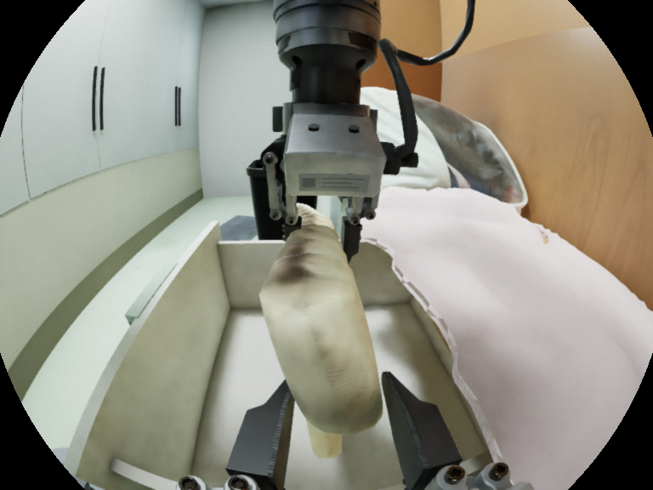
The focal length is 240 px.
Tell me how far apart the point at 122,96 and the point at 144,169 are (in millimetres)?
603

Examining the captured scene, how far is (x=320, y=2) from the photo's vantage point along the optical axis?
0.275 ft

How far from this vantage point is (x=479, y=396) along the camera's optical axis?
11.7 centimetres

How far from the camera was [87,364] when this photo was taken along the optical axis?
1.689 ft

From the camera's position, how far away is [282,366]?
80 mm

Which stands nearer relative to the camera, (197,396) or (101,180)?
(197,396)

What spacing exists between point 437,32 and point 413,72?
0.31 metres

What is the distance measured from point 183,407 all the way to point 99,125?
1.55 metres

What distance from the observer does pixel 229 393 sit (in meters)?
0.34

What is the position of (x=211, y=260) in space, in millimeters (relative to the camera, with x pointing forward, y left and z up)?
(438, 232, -32)

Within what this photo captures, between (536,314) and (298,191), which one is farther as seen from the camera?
(536,314)

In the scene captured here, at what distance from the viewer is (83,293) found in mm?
780

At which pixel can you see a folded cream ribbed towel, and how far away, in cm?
[331, 404], 7.2 cm

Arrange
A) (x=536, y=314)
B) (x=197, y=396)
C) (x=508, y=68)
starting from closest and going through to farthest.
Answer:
(x=536, y=314), (x=197, y=396), (x=508, y=68)

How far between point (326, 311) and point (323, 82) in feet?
0.43

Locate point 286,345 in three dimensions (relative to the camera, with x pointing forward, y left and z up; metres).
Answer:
(0.076, 0.014, -0.035)

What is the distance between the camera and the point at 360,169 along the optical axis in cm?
10.2

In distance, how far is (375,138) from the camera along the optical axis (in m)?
0.11
